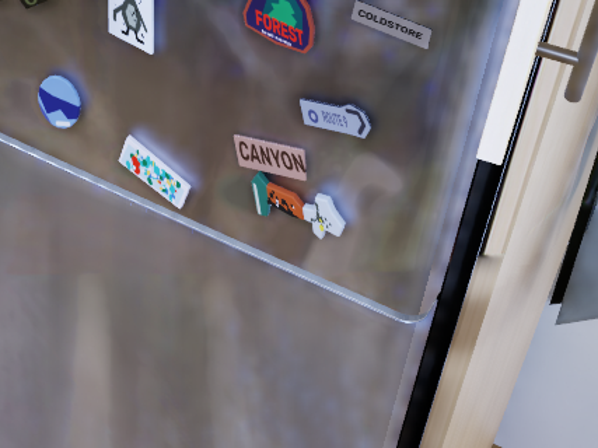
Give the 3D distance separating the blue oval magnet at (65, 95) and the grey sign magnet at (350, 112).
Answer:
0.37 m
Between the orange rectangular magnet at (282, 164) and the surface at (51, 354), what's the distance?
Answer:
0.63 m
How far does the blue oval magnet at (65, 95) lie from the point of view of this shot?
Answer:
1.55 m
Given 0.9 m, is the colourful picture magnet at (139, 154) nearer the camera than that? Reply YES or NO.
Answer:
NO
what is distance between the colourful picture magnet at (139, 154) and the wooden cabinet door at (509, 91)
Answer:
0.75 m
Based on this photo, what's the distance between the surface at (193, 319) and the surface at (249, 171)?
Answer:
0.30 m
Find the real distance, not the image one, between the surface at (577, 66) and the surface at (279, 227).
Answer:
0.69 m
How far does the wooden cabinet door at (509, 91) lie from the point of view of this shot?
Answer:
0.87 m
